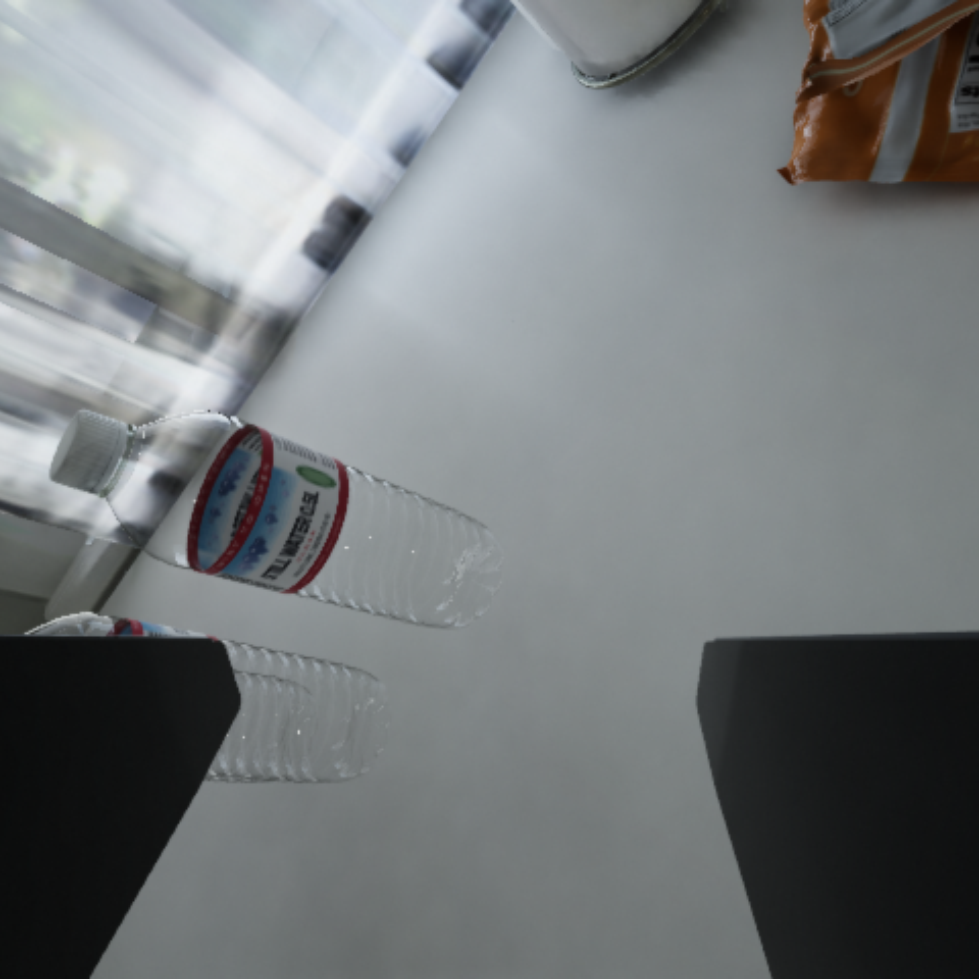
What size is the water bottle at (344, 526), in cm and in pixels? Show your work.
Physical span ≈ 17.1 cm
Endpoints: (115, 469), (501, 565)
Apparent span = √((501 - 115)² + (565 - 469)²) = 398 px
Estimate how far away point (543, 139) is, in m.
0.495
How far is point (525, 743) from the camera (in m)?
0.318
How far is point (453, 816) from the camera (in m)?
0.332
